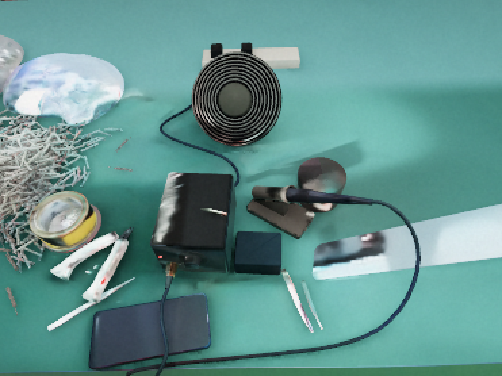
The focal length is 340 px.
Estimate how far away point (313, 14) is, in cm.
109.7
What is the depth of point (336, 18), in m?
1.08
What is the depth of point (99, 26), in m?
1.08
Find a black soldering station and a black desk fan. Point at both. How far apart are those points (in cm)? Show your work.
Black soldering station: at (181, 238), depth ≈ 49.3 cm
Black desk fan: at (230, 115), depth ≈ 67.4 cm
Offset in the image plane ≈ 22.8 cm
Depth offset = 67.4 − 49.3 = 18.1 cm
Straight-line distance = √(offset in the image plane² + depth offset²) = √(22.8² + 18.1²) = 29.1 cm
